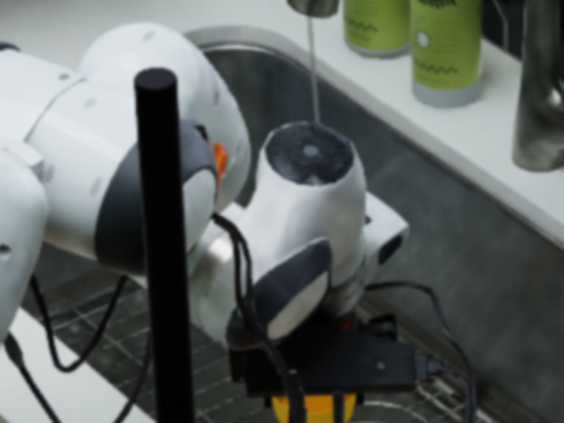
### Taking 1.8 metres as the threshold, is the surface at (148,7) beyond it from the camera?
yes

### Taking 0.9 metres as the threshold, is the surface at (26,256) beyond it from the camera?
yes

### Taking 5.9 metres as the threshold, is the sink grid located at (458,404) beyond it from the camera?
no

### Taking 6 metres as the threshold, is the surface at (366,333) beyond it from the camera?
no

